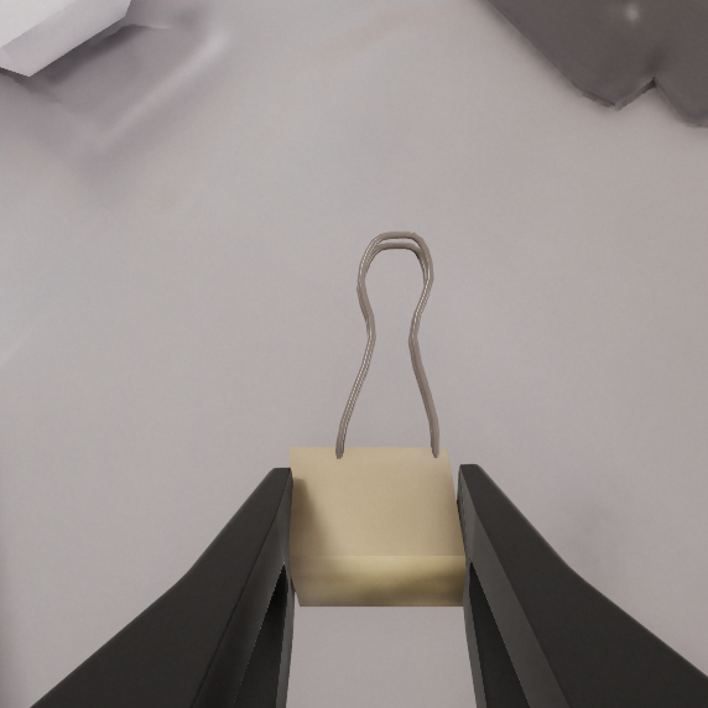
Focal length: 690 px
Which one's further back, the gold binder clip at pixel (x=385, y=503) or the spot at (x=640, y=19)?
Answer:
the spot at (x=640, y=19)
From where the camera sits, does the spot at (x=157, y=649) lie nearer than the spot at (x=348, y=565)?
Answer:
yes
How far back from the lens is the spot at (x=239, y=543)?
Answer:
8.3 centimeters
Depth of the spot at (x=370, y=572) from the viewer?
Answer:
10.3 centimeters
